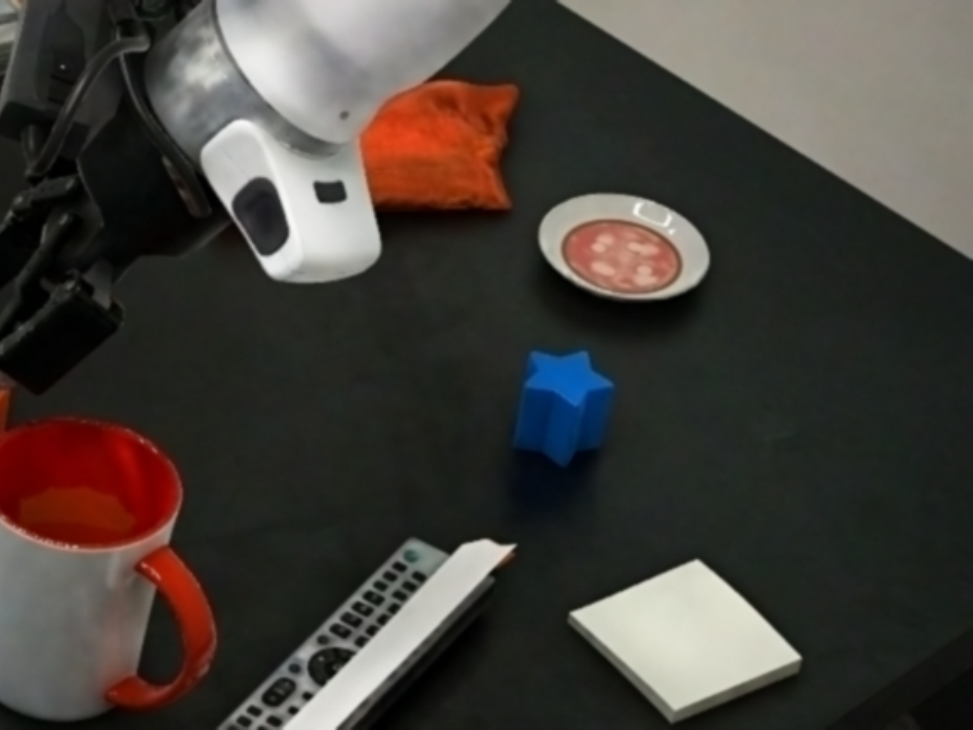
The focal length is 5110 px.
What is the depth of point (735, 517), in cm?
246.5
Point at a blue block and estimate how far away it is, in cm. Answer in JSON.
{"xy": [573, 416], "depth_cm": 245.4}
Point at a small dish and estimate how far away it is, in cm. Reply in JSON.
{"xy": [597, 249], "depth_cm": 261.1}
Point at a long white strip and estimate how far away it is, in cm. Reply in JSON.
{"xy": [364, 676], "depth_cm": 229.6}
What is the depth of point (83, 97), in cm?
208.7
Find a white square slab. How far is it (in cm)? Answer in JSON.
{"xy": [715, 646], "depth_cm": 237.1}
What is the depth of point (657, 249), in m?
2.618
